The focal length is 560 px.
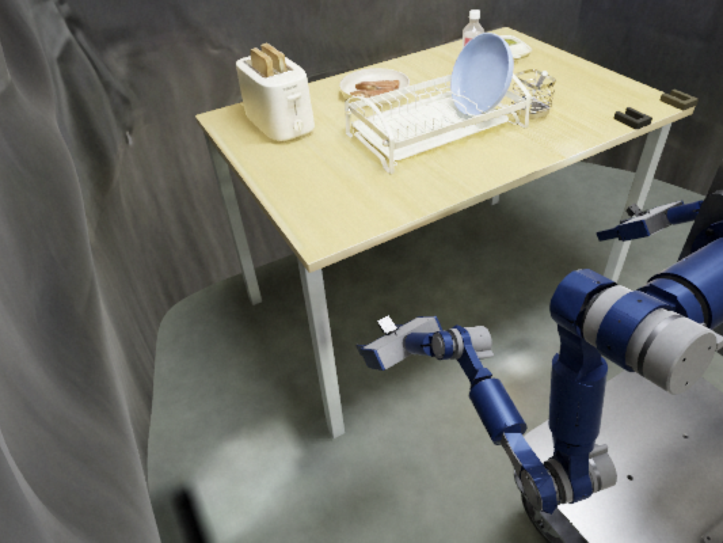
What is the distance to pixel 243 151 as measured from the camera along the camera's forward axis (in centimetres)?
150.2

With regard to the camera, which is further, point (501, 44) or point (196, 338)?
point (196, 338)

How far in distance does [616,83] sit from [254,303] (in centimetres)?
142.9

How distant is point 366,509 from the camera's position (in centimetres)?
151.1

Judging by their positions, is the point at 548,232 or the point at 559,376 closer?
the point at 559,376

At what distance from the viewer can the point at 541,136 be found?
4.829 ft

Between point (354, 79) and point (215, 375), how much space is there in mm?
1071

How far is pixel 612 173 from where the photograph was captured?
2632mm

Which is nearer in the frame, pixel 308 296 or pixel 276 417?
pixel 308 296

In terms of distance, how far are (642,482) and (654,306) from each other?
75.6 cm

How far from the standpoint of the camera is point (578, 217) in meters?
2.395

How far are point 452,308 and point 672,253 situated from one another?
3.060 ft

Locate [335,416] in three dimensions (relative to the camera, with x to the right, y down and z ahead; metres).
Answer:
(-0.074, 0.416, 1.608)

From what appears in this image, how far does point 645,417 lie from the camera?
1.255 m

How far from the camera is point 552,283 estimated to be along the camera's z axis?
83.12 inches

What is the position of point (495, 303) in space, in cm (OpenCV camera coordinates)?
(49.4, 11.8, 205.0)

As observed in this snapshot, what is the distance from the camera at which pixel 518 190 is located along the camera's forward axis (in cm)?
256.9
